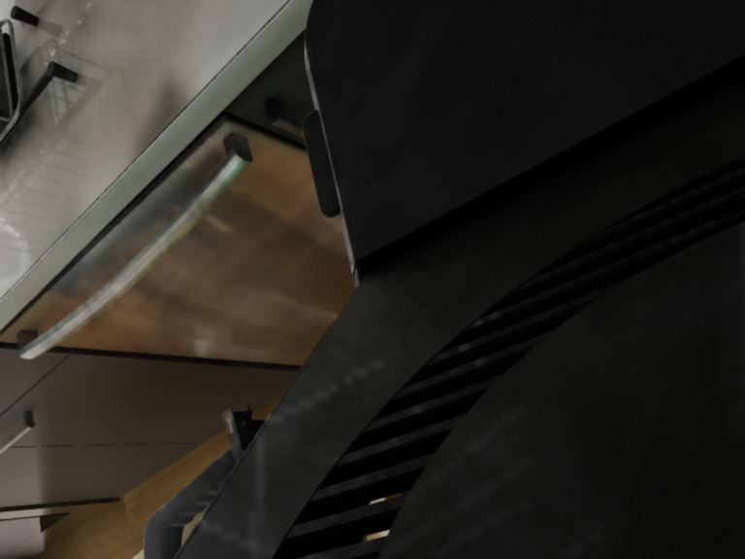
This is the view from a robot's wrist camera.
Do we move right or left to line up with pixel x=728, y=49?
right
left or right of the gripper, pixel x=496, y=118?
right
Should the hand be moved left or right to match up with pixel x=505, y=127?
right
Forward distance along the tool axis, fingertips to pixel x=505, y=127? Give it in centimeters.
6.5
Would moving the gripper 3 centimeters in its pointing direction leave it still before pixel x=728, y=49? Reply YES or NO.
YES
